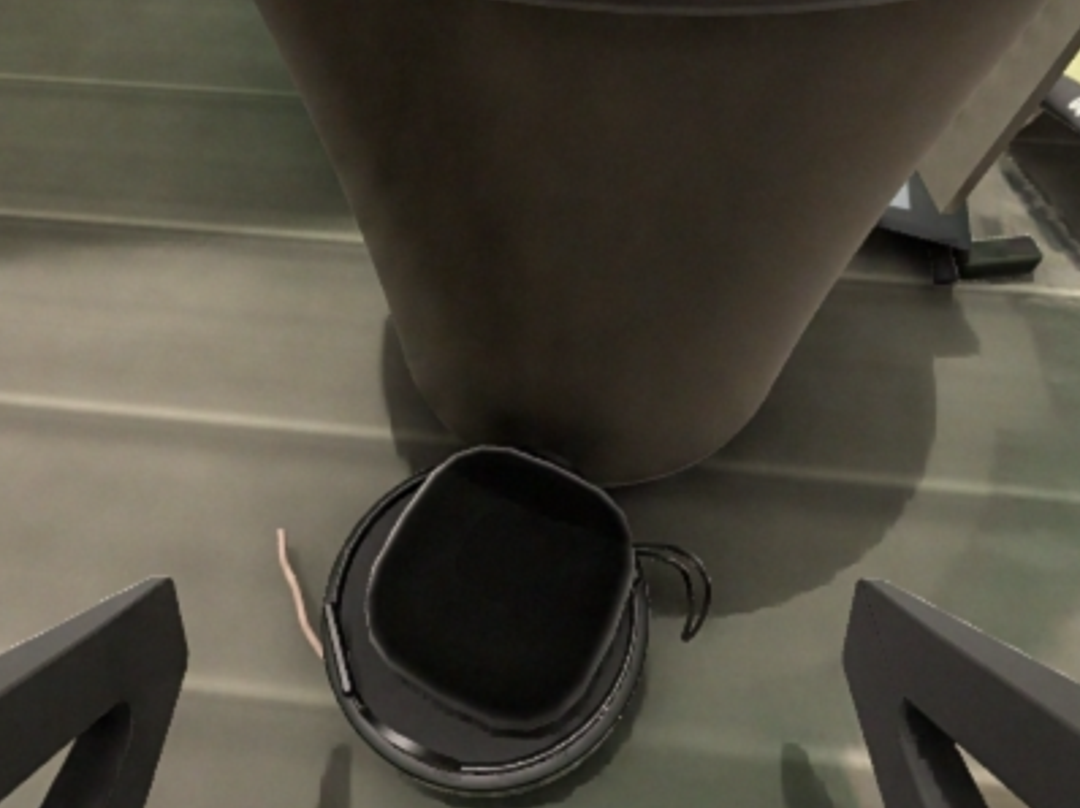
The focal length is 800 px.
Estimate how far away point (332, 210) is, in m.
0.250
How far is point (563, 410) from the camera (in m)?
0.160
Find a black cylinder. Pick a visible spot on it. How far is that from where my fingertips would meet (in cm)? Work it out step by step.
Where the fingertips would meet: pixel (515, 618), depth ≈ 10.3 cm
Black cylinder: pixel (416, 643), depth ≈ 13.8 cm
Ahead = object depth - fingertip depth = 13.8 - 10.3 = 3.5 cm
Right of the fingertips ≈ -1.7 cm
Down from the fingertips ≈ 1.7 cm
Straight-line distance = √(ahead² + right² + down²) = √(3.5² + (-1.7)² + 1.7²) = 4.2 cm
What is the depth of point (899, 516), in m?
0.191
